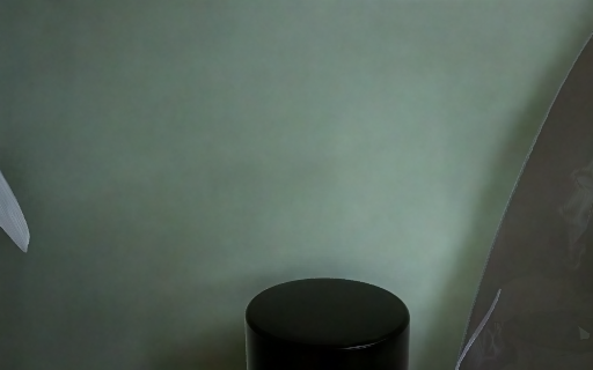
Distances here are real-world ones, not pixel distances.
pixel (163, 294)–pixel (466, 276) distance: 121 mm
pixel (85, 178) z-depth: 192 mm
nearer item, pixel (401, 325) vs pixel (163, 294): Pixel (401, 325)
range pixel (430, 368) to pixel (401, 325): 91 mm
